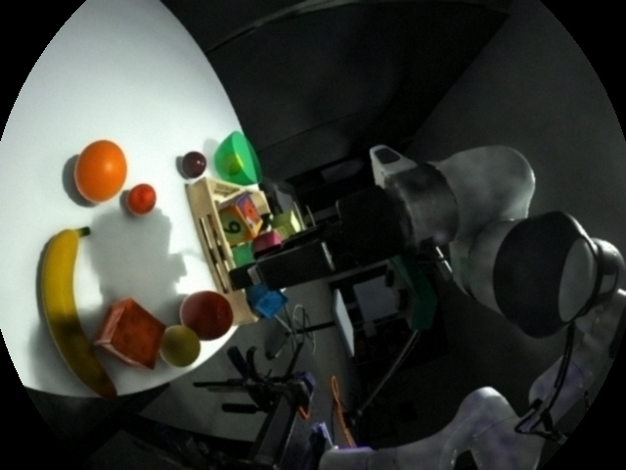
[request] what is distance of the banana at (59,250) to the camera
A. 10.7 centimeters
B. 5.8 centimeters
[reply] A
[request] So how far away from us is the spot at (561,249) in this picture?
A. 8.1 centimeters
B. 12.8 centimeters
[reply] A
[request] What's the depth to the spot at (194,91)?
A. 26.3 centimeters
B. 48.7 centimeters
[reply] B
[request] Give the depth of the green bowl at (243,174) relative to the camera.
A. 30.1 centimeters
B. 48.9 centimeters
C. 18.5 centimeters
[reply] B
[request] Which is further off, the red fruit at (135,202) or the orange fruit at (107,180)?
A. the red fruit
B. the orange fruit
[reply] A
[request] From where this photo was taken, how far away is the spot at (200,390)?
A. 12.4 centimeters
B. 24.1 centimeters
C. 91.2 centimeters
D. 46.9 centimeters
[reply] C
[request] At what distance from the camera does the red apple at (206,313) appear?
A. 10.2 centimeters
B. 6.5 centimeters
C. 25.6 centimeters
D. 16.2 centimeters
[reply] C
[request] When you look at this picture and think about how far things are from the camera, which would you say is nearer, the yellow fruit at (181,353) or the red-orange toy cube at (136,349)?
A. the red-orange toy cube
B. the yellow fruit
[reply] A
